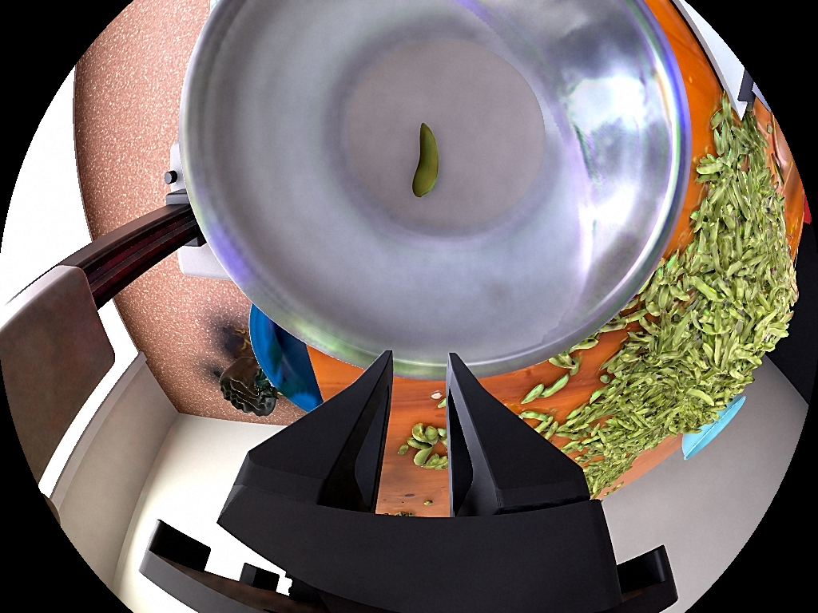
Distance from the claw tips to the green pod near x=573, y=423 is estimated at three hundred fifteen millimetres.
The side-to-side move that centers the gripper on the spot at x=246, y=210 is eighty millimetres left.
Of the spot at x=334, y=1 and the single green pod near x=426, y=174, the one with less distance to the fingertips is the single green pod near x=426, y=174.
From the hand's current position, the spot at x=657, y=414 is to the right.
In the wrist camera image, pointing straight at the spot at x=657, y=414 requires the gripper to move down.
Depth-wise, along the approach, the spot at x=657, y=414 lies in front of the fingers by ninety-eight millimetres.
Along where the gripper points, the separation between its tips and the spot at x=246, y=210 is twenty-four millimetres.
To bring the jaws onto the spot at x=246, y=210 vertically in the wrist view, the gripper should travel sixty-one millimetres up.
